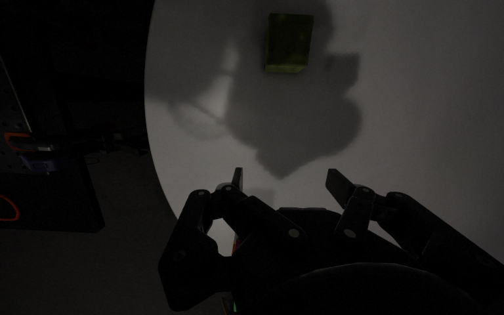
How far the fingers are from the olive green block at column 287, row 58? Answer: 146 millimeters
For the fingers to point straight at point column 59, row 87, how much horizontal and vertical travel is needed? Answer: left by 350 millimeters, then up by 88 millimeters
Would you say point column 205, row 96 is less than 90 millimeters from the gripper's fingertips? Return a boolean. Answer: false
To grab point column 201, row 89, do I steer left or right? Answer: left
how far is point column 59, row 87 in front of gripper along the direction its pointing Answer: 123 millimeters
